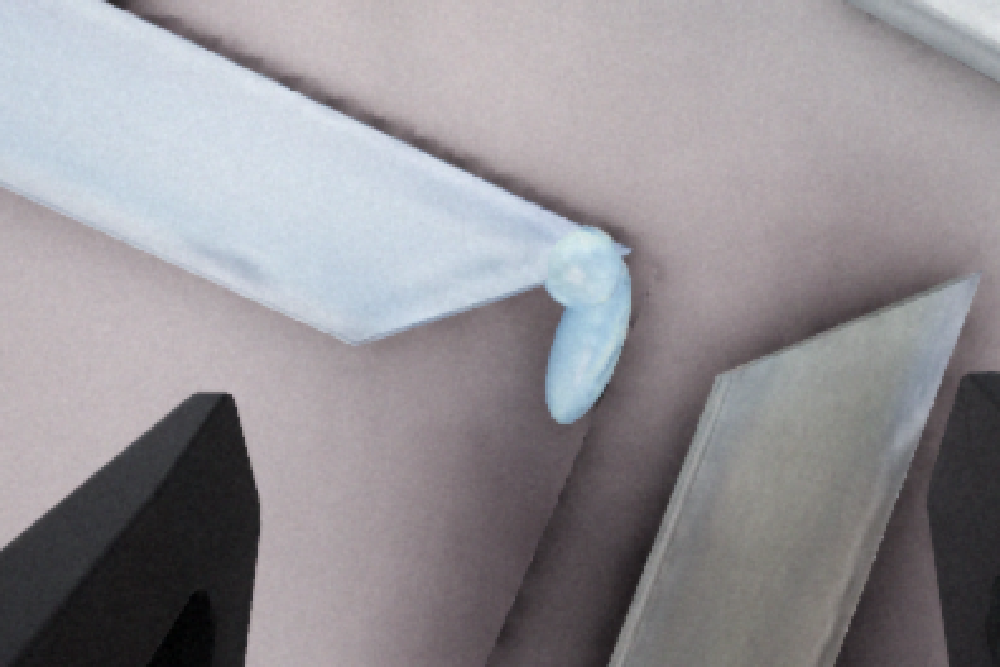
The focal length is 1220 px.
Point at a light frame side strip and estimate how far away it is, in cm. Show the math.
Position in the image: (779, 438)
Endpoints: (669, 501), (865, 575)
Apparent size = sqrt((865 - 669)**2 + (575 - 501)**2) = 210 px
Real size ~ 3.1 cm
Distance = focal length * real size / apparent size = 1220 * 3.1 / 210 = 18.0 cm
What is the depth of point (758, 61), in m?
0.187
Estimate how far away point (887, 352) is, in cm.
17.9
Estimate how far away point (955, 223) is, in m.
0.191
